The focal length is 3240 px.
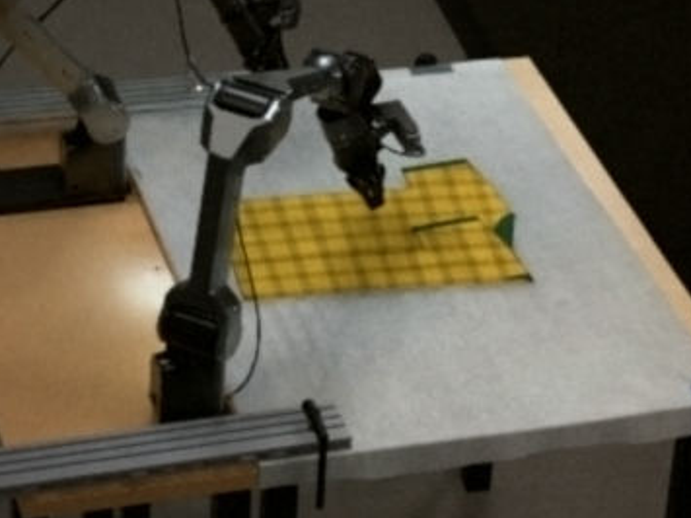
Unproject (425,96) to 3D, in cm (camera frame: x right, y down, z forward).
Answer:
(11.9, -24.2, 484.0)

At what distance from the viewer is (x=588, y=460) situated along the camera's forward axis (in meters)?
5.39

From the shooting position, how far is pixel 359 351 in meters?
4.29

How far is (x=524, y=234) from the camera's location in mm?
4545

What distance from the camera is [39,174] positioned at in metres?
4.61

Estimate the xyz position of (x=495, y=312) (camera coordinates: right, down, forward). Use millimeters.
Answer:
(202, 72, 4384)

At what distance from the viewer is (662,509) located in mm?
5292

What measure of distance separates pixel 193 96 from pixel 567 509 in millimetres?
1008

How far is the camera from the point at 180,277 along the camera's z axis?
14.488 feet

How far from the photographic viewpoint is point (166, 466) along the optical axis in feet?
13.27

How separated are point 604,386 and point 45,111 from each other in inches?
38.43

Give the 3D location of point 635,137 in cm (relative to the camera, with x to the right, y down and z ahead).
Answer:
(49.0, -20.6, 550.4)

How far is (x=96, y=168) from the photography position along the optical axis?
4554 millimetres

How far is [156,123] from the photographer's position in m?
4.74
